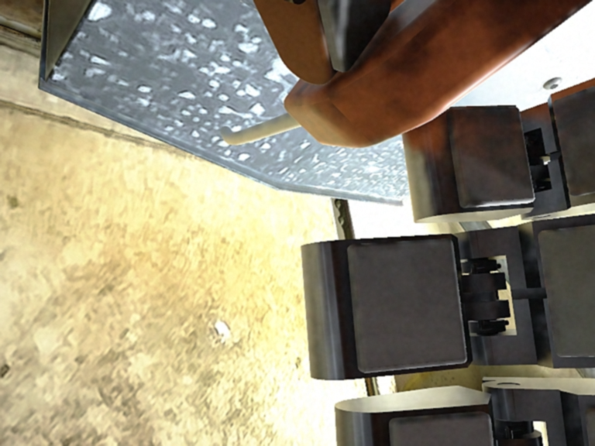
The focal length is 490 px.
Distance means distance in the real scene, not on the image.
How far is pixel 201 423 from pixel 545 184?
1.536ft

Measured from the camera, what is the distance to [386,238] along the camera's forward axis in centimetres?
10.5

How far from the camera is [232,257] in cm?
62.7

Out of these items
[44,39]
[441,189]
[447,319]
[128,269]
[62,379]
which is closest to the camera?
[447,319]

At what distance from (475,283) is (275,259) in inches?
22.35

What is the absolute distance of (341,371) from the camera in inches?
3.92

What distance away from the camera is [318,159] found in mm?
487

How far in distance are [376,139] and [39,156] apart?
0.48 metres

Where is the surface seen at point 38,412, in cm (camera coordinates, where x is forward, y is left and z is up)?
(42.1, 22.3, -16.3)

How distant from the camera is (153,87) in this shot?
1.283 ft

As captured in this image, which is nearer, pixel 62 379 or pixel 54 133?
pixel 62 379

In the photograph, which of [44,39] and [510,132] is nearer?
[510,132]

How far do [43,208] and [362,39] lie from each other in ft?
1.52

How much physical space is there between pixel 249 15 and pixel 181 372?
36.6 centimetres

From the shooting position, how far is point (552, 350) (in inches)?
4.03

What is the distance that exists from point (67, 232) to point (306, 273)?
455 mm

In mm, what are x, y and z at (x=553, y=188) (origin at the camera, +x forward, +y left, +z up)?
(137, -71, 10)

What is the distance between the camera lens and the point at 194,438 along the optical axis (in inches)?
19.86

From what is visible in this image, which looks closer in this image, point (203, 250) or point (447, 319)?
point (447, 319)

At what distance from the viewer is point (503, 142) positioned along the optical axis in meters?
0.13

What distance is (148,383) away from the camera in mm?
494

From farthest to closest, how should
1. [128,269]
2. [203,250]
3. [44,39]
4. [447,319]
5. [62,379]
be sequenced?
[203,250]
[128,269]
[62,379]
[44,39]
[447,319]

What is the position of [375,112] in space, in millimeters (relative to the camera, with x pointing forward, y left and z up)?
(119, -19, 27)
